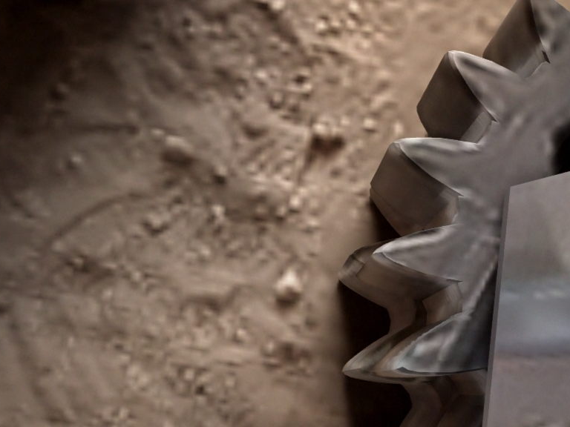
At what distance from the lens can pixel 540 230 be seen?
22.4 centimetres

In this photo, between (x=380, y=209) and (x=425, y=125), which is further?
(x=380, y=209)

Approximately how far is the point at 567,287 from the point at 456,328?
2.9cm

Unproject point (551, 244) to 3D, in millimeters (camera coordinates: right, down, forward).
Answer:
(67, 8, 224)

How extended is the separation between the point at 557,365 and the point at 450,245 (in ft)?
0.128

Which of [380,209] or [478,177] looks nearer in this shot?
[478,177]

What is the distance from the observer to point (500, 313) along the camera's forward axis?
220mm

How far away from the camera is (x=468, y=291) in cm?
22.6

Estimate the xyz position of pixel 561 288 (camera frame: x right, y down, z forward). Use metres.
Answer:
(0.068, 0.019, 0.222)

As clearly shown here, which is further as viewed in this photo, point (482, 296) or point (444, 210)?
point (444, 210)

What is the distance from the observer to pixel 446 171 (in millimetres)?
232

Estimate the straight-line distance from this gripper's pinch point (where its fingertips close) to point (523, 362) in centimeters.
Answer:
12.6

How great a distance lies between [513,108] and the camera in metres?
0.236

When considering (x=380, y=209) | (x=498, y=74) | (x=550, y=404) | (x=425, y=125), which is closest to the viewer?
(x=550, y=404)

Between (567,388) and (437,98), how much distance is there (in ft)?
0.299

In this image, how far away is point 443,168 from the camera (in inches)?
9.14

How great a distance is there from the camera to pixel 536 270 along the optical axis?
0.222 m

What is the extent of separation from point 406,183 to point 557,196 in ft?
0.139

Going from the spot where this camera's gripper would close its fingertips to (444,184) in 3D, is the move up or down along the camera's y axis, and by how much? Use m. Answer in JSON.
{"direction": "up", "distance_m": 0.021}

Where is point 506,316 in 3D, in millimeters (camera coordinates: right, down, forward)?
(54, 25, 220)

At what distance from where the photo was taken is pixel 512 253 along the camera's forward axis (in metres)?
0.223

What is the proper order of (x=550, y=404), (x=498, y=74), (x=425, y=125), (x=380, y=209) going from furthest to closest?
(x=380, y=209), (x=425, y=125), (x=498, y=74), (x=550, y=404)

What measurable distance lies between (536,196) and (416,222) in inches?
2.29

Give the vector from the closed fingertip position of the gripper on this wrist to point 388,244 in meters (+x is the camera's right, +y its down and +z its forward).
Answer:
(0.027, -0.005, 0.119)

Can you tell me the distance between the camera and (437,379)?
0.897ft

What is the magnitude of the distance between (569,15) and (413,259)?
0.080m
